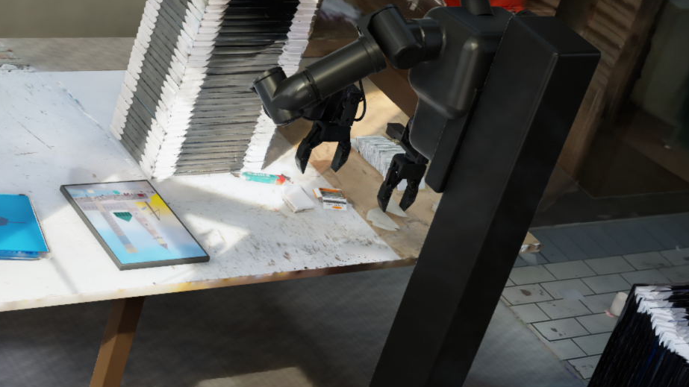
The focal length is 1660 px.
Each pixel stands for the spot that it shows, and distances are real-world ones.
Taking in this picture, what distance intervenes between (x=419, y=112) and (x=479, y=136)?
20.5cm

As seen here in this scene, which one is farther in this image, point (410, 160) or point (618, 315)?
point (618, 315)

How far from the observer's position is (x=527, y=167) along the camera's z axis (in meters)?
3.77

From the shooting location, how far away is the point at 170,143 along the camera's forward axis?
4.25 m

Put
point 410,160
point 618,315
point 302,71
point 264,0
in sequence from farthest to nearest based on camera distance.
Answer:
point 618,315 → point 410,160 → point 264,0 → point 302,71

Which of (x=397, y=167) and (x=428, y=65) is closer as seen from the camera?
(x=428, y=65)

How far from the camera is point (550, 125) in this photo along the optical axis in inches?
146.83

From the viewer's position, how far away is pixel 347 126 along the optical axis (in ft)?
13.60

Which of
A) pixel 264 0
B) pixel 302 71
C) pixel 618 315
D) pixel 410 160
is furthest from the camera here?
pixel 618 315

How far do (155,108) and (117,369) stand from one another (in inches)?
26.55

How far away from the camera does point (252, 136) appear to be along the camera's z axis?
4.38 m

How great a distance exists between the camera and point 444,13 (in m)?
3.84

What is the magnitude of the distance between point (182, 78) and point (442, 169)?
715 mm

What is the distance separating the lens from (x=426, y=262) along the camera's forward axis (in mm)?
3999

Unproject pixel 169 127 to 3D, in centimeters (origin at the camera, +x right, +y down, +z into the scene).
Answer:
(-44.6, -16.7, 421.1)

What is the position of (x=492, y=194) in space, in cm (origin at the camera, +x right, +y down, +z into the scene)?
(33.9, 0.2, 379.6)

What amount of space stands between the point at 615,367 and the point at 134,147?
4.864 feet

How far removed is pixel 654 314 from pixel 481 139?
0.96 metres

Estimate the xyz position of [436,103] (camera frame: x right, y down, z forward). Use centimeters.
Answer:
(21.4, -21.0, 385.8)

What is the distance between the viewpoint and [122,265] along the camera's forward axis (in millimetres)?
3886

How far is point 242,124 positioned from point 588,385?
1.32 meters

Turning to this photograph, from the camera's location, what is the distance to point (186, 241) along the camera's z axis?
4058 millimetres

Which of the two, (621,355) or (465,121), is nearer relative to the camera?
(465,121)
